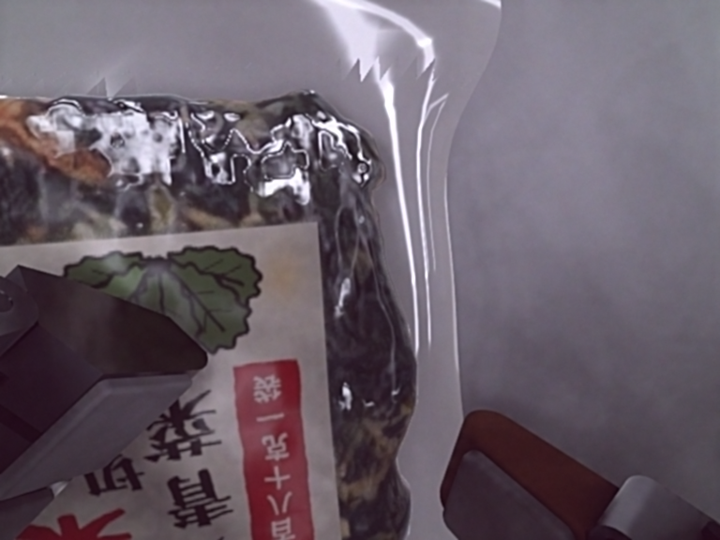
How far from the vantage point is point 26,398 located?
56 mm

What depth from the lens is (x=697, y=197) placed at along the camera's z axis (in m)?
0.11

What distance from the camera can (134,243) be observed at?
0.270 feet

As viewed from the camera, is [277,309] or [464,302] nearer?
[277,309]

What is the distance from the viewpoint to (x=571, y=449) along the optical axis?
12.1 cm

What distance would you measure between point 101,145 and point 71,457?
0.202 ft

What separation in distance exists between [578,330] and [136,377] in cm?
11.8

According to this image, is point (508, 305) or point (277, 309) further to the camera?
point (508, 305)

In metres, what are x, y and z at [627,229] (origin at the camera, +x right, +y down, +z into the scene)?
(0.080, -0.012, 0.112)

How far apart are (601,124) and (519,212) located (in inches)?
1.33

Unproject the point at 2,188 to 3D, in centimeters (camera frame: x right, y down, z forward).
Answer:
(-7.6, -1.7, 7.9)

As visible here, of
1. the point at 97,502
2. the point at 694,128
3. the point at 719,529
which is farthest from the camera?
the point at 694,128

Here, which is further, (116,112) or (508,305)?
(508,305)

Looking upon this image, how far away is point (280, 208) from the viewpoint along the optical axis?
0.283ft

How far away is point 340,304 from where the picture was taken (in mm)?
88

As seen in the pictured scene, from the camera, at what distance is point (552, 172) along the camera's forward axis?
0.11m

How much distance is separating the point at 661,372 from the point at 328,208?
4.73 inches

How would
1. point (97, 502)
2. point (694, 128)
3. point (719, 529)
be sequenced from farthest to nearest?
point (694, 128) → point (97, 502) → point (719, 529)

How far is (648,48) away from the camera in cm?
10.5

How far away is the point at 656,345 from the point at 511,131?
0.273ft

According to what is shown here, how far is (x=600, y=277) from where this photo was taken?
11.3cm

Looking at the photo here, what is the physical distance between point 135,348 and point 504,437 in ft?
0.26

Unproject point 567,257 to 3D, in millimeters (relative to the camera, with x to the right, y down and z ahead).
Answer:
(62, -4, 111)
